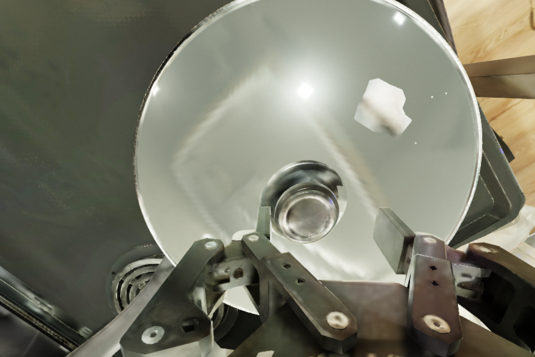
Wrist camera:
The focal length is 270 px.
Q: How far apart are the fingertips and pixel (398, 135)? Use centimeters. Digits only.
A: 7.6
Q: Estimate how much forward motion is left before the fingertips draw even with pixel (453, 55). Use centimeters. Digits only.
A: 4.7
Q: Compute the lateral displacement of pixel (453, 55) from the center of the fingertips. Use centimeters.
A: 8.3 right
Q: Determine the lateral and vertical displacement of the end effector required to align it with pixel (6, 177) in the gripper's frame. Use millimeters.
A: 331 left / 16 down
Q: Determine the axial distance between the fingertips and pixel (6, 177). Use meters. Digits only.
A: 0.126
